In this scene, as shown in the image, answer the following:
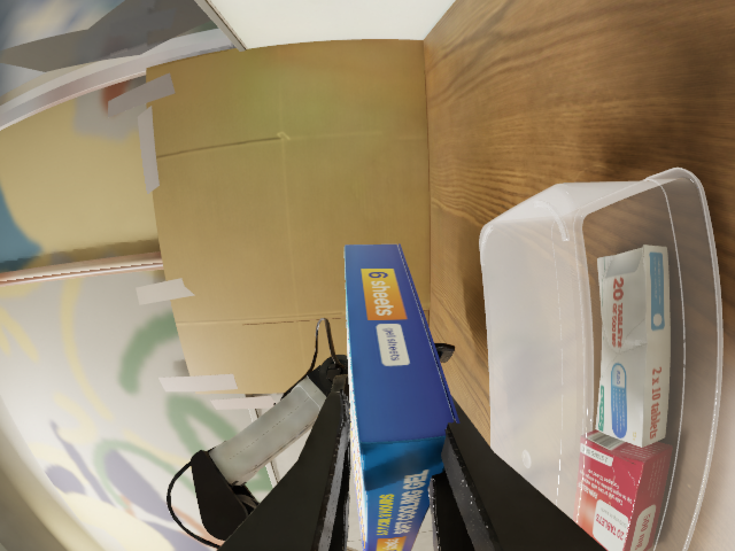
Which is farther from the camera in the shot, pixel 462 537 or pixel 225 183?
pixel 225 183

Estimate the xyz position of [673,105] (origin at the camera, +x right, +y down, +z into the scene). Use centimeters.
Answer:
(18.1, -10.1, 14.0)

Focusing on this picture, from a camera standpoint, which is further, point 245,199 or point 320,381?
point 245,199

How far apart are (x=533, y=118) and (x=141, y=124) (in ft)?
2.434

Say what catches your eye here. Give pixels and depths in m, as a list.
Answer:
- blue box (385, 434): 0.079 m

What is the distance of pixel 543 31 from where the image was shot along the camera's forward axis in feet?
0.820

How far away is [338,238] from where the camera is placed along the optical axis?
737 mm

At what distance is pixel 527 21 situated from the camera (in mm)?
269

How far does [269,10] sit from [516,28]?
374 millimetres

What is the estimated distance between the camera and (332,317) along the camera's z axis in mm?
790

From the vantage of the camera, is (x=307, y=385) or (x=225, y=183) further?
(x=225, y=183)

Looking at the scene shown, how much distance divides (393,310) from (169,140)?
0.734 meters

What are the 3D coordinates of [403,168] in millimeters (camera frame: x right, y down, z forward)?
(73, -218, 704)

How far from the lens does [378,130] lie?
676 mm

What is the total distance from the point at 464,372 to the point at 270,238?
0.463m

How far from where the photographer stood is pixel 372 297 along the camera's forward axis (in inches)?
4.99

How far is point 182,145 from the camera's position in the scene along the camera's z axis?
2.120ft

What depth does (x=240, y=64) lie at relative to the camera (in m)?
0.608
